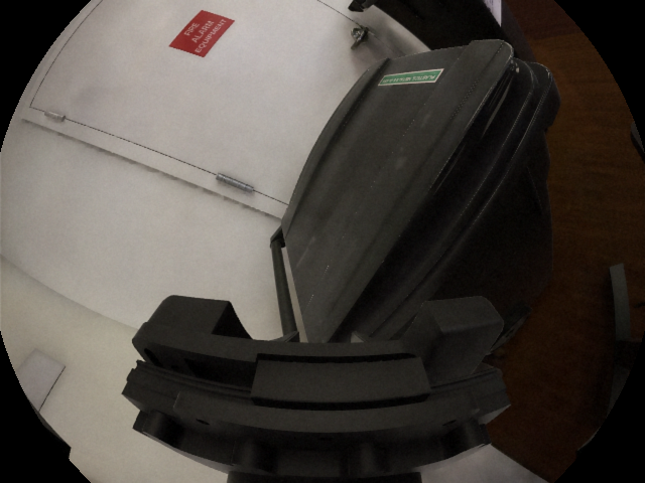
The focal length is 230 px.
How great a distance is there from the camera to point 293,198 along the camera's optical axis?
1.890 ft

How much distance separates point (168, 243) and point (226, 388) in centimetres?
74.6

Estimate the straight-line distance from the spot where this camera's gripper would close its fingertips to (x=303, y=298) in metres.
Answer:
0.242

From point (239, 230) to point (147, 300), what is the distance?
412 millimetres

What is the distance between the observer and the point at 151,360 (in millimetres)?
38

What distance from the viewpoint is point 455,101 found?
0.184 metres

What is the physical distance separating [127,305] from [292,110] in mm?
886

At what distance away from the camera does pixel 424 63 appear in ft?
0.906

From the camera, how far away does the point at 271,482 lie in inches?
1.11

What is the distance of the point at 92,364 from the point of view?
0.328 metres

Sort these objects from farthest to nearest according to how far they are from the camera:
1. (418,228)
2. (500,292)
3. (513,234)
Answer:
(500,292), (513,234), (418,228)

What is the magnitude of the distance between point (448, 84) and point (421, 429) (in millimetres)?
307

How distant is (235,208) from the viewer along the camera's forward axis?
69.2 cm

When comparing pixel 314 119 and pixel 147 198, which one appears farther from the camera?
pixel 314 119

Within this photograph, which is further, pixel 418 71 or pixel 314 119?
pixel 314 119

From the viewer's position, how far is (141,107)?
1.574 ft

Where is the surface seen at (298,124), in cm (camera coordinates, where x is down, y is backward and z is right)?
(-40.0, -71.3, -8.1)

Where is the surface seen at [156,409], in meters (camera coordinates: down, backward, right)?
(0.032, -0.027, -0.031)

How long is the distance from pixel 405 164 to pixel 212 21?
898 mm

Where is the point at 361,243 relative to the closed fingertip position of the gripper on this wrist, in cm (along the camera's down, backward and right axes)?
(-6.4, -10.9, 4.2)

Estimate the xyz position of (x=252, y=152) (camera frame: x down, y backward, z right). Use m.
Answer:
(-0.282, -0.670, -0.222)

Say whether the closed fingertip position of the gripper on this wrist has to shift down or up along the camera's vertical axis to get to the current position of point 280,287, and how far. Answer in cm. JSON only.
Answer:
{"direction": "down", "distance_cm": 3.2}

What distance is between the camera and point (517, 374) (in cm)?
56.9

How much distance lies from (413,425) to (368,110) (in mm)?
467

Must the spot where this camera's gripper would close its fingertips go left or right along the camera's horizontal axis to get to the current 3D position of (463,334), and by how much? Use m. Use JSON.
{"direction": "right", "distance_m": 0.028}

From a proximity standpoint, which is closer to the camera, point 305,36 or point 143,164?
point 143,164

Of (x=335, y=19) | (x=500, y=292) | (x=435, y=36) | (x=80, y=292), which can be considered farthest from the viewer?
(x=335, y=19)
